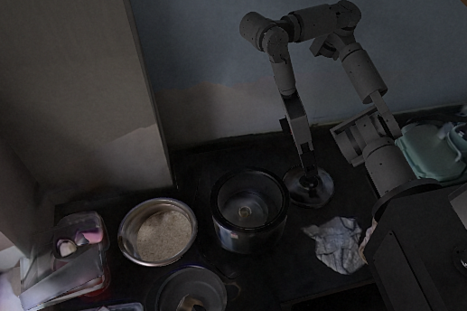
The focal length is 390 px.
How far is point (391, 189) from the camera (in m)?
0.85
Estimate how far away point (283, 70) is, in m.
0.91
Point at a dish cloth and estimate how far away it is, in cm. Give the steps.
Pixel: (343, 245)
Endpoints: (321, 216), (356, 270)
Apparent span = sqrt((356 - 321)**2 + (270 - 216)**2) = 64 px
Real span ~ 21.3 cm
Depth = focal length * real span / apparent span = 390 * 21.3 / 64 = 129.8 cm
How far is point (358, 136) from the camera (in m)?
0.97
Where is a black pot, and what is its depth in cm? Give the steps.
Pixel: (250, 202)
Endpoints: (235, 252), (258, 167)
Apparent span = sqrt((258 - 235)**2 + (252 - 167)**2) = 88 px
Real span ~ 27.1 cm
Depth = focal length * real span / apparent span = 390 * 27.1 / 88 = 120.1 cm
